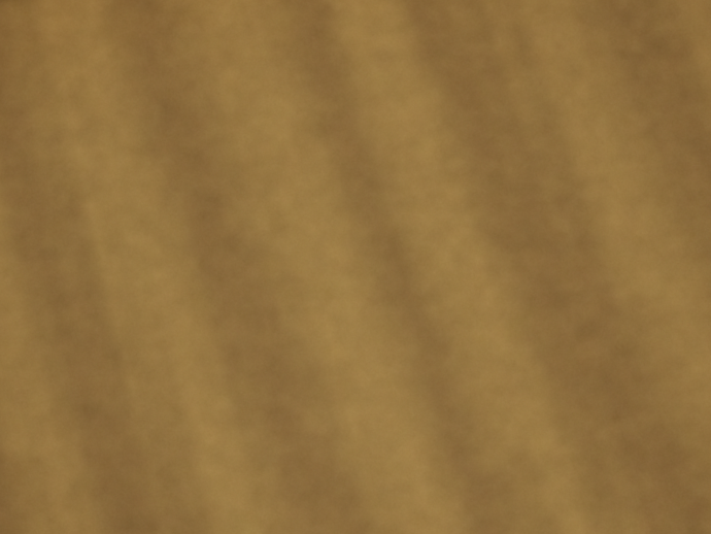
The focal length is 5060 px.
Input: Give the depth of pixel (x=201, y=452) relative to the camera.
[A] 26.8 inches
[B] 18.1 inches
Output: A
Input: How far back from the lens is pixel (x=509, y=24)?
[A] 28.7 inches
[B] 63.8 inches
[C] 42.8 inches
Output: A
Input: What distance is pixel (x=74, y=389) from the camera at?
[A] 27.2 inches
[B] 46.4 inches
Output: A
Input: From this vantage point, how far off is pixel (x=698, y=379)?
[A] 16.4 inches
[B] 26.8 inches
Output: B
Input: How far away from the viewer does pixel (x=619, y=486) sit?
[A] 26.3 inches
[B] 15.7 inches
Output: A
